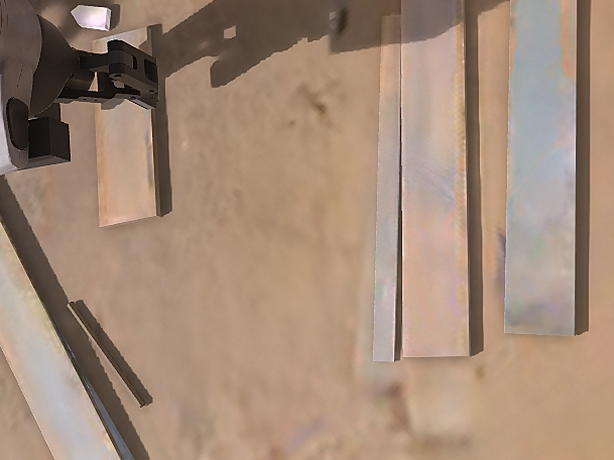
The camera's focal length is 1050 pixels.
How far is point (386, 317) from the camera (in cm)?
76.7
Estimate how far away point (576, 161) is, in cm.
74.6
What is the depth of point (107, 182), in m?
0.852
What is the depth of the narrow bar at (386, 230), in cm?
79.7
